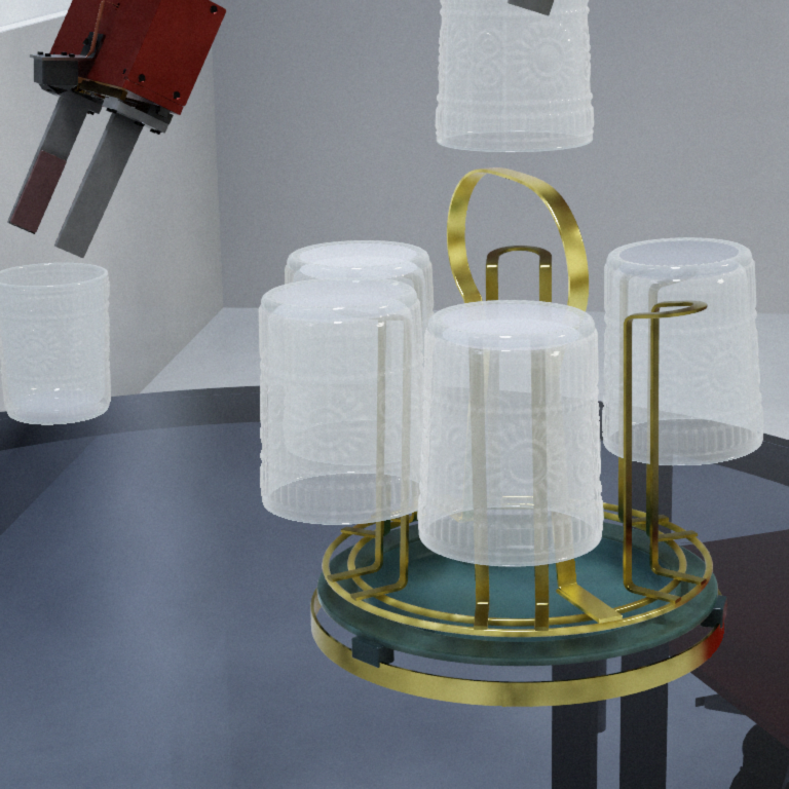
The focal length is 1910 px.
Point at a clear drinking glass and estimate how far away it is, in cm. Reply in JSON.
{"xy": [519, 458], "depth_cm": 77.0}
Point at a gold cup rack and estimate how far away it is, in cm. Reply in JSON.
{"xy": [529, 611], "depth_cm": 91.2}
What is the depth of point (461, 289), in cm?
92.9
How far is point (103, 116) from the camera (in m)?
2.781
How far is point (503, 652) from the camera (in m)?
0.839
